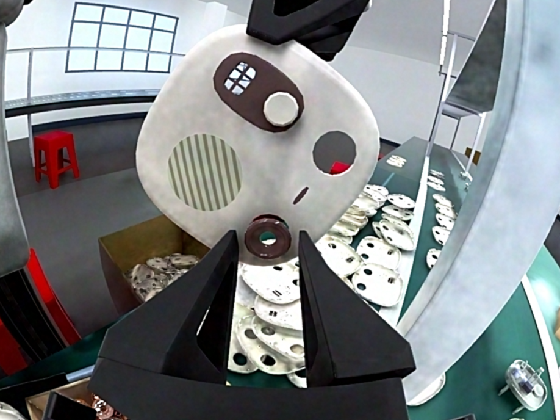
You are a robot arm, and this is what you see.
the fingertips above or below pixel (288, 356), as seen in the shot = above
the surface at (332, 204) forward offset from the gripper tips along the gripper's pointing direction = 0.7 cm
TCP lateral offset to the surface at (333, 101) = right 2.8 cm
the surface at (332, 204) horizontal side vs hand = right
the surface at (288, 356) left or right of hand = right
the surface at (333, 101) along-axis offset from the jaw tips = 2.0 cm
